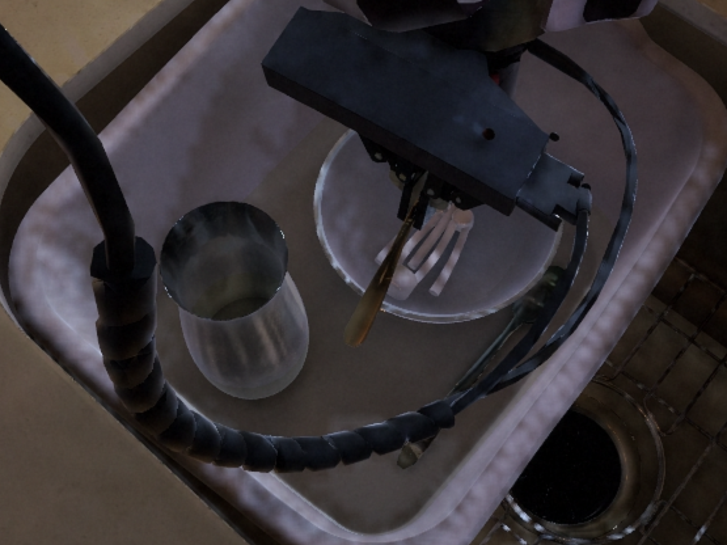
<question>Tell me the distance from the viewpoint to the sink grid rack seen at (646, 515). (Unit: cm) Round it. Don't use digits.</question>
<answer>Sixty-six centimetres</answer>
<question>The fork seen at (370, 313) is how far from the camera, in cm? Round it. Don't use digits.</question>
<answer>Sixty centimetres</answer>
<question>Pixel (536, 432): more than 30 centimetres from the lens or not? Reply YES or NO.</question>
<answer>YES</answer>
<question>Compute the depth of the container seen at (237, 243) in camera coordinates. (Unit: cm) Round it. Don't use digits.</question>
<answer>Sixty-two centimetres</answer>
